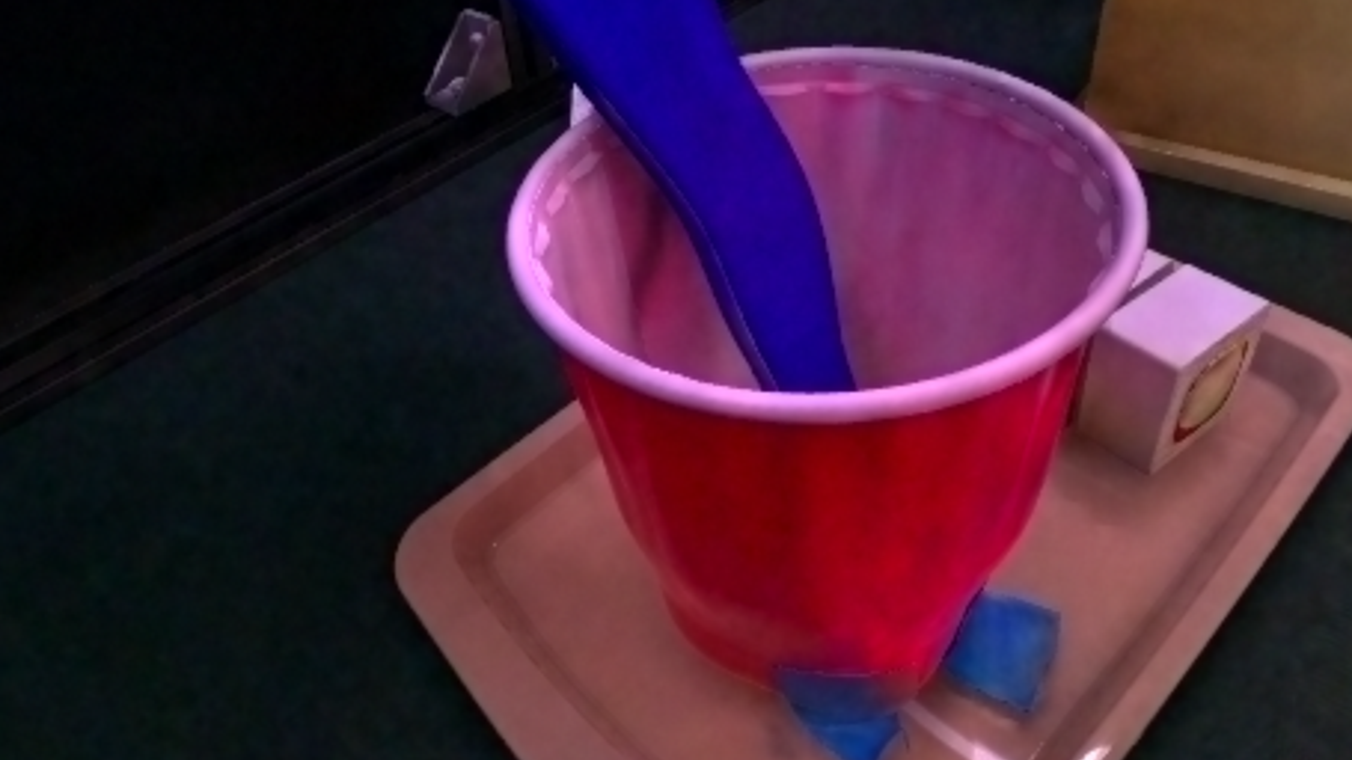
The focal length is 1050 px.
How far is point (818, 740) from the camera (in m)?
0.213
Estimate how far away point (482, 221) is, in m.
0.383
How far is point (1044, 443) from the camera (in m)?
0.163
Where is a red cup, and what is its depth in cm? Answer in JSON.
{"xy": [1005, 179], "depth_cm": 19.2}
